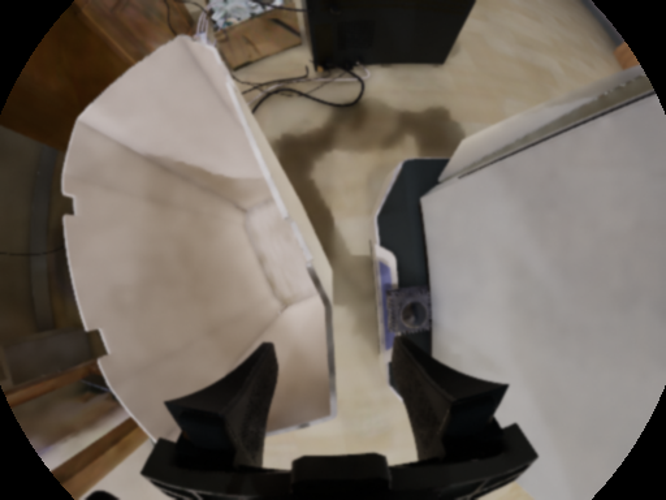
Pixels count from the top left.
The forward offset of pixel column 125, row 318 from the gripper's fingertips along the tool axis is 0.028 m.
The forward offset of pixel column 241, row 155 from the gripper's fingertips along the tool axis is 0.276 m.
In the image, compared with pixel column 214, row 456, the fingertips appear higher.
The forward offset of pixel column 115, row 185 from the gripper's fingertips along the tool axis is 0.095 m.
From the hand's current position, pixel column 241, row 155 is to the left.
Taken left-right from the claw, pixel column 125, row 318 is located 0.182 m left.
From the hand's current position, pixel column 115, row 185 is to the left.
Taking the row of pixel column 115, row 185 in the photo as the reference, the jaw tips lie below it.
